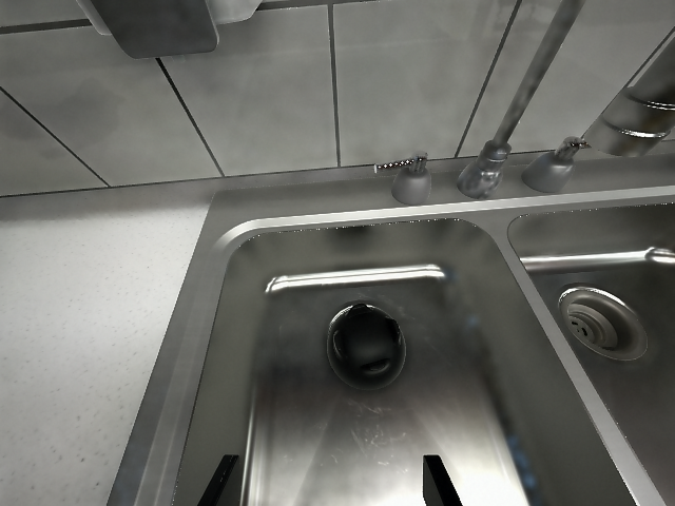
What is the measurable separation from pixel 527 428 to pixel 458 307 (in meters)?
0.16

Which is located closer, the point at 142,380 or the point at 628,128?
the point at 628,128

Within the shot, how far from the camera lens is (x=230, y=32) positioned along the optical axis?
10.00 inches

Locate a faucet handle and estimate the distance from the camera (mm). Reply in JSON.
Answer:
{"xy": [573, 149], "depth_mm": 302}

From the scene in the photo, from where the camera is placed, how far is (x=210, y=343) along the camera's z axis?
257 mm

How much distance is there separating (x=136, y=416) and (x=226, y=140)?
352 millimetres

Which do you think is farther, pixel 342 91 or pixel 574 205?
pixel 574 205

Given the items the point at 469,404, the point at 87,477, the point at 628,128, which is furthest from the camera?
the point at 469,404

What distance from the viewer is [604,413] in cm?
20.4

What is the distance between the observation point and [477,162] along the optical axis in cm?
32.1

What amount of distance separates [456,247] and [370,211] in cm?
15.4

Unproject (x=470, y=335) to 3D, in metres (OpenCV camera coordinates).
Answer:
(0.203, 0.126, 0.352)

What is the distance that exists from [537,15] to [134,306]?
0.57m

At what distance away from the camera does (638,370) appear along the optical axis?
327 mm

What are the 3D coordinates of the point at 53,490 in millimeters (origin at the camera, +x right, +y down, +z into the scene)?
(-236, 198, 193)

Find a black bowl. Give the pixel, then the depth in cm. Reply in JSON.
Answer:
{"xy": [355, 336], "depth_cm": 31.8}

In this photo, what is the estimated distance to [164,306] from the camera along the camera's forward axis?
28.0cm

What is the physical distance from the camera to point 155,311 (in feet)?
0.91

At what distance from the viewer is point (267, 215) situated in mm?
346
